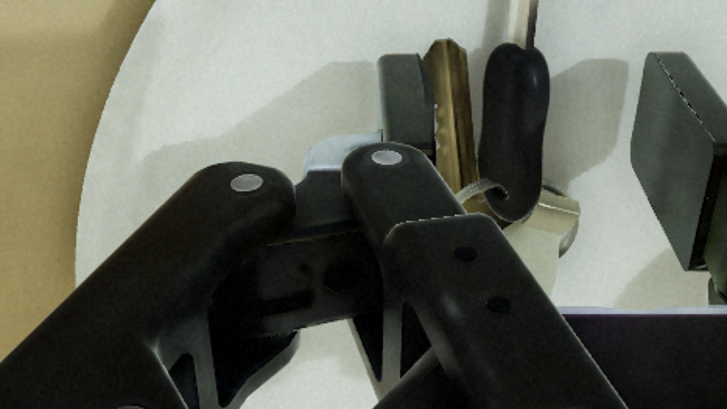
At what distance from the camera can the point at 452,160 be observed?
0.184m

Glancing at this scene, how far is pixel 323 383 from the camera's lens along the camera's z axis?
0.713ft

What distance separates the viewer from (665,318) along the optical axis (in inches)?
3.90

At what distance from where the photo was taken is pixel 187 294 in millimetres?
101

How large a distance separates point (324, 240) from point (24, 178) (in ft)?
0.341

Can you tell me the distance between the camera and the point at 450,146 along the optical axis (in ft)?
0.599

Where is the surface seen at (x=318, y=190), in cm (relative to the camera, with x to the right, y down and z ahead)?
(-0.6, -0.2, 12.9)

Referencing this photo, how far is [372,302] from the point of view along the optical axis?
12.9 cm

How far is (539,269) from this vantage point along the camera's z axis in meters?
0.188

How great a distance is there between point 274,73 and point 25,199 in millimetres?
65

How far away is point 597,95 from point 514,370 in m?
0.107

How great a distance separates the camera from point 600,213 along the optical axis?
7.56 inches

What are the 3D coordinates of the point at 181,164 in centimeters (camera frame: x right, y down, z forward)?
(-3.7, -0.8, 18.9)

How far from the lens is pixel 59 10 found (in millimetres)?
180

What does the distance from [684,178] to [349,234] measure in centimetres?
5.6

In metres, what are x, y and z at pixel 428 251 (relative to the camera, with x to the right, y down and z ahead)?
(0.007, 0.005, 0.098)
